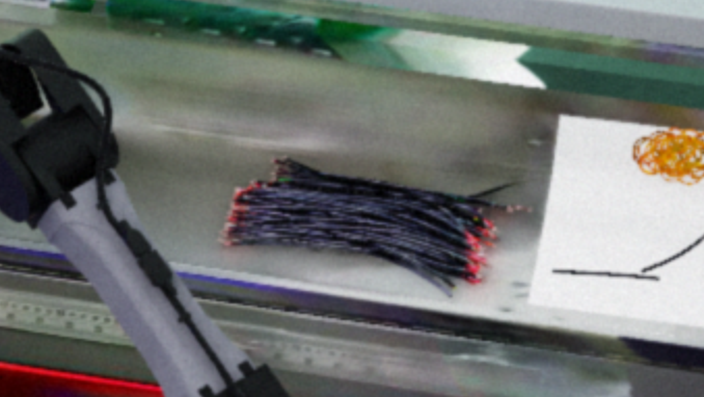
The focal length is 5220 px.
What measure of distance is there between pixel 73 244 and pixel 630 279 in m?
0.532

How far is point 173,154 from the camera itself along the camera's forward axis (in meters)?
4.453

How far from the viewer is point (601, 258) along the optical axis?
4.327 meters

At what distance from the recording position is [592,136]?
4412 millimetres

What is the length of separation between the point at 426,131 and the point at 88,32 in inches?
12.59

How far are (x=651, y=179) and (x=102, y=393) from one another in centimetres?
49.4

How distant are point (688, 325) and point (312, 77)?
430mm

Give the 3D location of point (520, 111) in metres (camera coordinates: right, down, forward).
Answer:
(0.143, -0.074, 4.435)

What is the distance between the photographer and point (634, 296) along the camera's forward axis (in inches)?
168.93

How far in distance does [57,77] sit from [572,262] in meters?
0.524

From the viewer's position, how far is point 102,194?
4003 mm

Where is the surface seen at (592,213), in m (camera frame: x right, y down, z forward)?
(0.201, 0.012, 4.367)

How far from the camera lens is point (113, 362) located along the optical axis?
4319 millimetres

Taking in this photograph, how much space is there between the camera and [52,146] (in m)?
4.012

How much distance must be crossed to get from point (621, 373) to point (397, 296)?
0.680 feet

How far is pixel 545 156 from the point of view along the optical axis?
14.469 feet

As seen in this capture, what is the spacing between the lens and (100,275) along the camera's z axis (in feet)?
13.160

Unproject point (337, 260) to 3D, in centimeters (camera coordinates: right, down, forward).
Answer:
(-1.2, 5.2, 434.4)
